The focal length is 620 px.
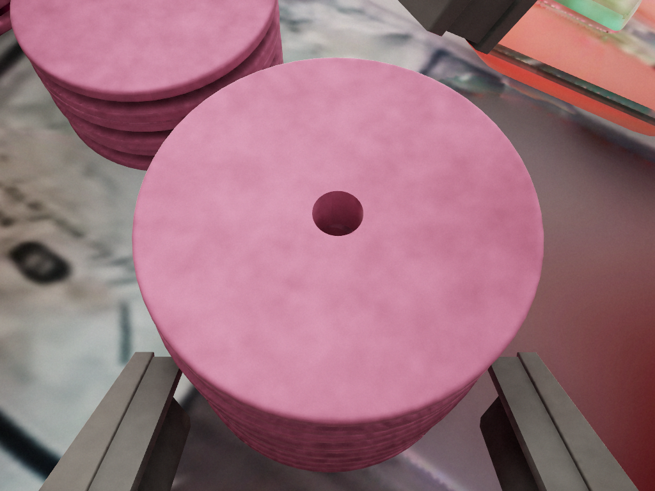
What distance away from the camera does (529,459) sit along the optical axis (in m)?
0.120

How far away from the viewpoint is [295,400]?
4.55 inches

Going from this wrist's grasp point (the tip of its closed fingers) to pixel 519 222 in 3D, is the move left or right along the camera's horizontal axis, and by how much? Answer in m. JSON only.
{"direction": "right", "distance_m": 0.039}

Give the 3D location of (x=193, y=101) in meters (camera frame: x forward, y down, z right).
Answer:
(0.199, -0.046, -0.043)

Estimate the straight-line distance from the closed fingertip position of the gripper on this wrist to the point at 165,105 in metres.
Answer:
0.099

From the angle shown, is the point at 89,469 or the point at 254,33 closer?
the point at 89,469

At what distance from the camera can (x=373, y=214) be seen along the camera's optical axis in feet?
0.435

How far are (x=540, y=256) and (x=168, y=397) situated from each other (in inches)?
3.39

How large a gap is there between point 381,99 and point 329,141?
17mm

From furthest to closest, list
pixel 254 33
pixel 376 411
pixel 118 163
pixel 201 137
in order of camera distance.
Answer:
1. pixel 118 163
2. pixel 254 33
3. pixel 201 137
4. pixel 376 411

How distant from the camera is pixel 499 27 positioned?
0.371ft

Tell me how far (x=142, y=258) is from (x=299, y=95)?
0.053 meters

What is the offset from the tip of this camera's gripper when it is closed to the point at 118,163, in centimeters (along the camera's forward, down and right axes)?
(6.3, -6.3, -8.0)

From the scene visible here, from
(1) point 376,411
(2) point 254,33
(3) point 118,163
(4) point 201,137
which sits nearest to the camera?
(1) point 376,411

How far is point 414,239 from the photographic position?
0.130m

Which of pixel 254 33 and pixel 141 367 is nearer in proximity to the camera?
pixel 141 367

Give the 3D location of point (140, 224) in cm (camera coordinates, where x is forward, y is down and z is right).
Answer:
(13.1, -0.4, -4.0)

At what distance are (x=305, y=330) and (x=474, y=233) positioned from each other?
4.1 centimetres

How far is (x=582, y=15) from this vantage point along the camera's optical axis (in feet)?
0.856

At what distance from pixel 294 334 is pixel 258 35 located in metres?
0.115

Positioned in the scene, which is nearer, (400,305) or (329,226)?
(400,305)

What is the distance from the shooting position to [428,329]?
12.1 centimetres

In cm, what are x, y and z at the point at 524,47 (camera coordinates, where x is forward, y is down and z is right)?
(25.3, -8.1, 8.0)

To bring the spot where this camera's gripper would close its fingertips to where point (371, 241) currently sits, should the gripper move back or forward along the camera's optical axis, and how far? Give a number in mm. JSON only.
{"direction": "back", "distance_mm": 37}

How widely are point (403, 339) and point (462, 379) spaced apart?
0.013 metres

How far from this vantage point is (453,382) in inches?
4.61

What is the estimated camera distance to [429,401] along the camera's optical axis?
0.116 meters
